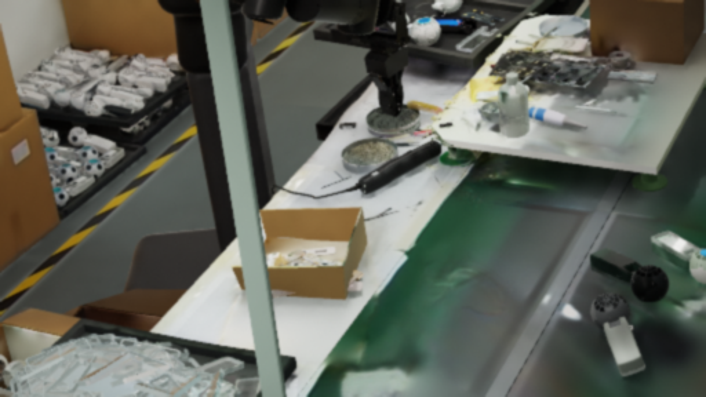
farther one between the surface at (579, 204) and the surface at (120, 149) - The surface at (120, 149)
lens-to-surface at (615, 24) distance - 3.11 m
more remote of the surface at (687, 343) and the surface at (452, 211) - The surface at (452, 211)
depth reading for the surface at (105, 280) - 4.19 m
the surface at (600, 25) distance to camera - 3.13 m
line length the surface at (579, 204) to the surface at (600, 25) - 0.47 m
